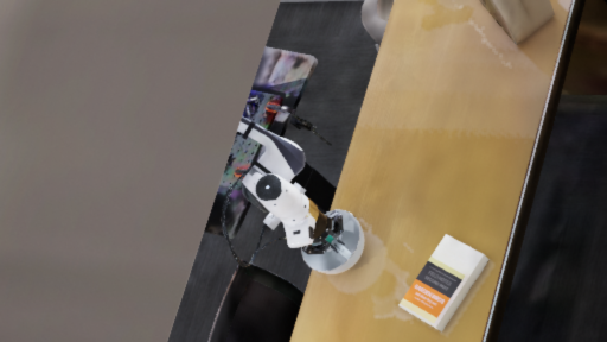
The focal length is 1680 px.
Judging from the image, the book is about 0.22 meters long.
The book sits 4.14 meters from the camera.
